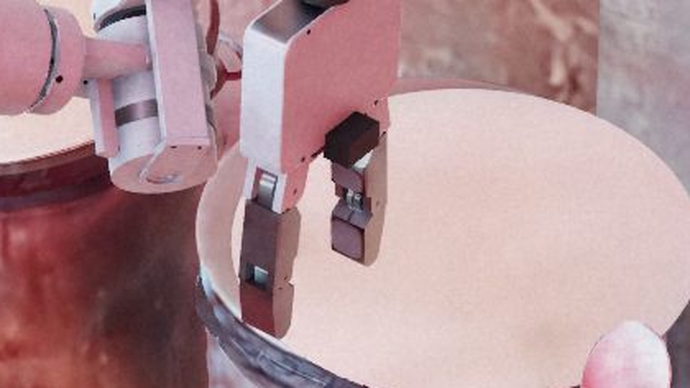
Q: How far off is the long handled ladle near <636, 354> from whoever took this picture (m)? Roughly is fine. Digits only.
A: 3.9
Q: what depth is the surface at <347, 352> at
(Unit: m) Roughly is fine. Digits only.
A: 4.1
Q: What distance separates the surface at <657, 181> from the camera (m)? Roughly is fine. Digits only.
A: 4.2
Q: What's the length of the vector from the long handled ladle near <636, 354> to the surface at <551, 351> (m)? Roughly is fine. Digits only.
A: 0.2
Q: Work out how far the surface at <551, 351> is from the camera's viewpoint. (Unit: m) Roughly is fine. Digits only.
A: 4.1
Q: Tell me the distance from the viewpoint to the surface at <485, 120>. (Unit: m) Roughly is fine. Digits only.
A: 4.3
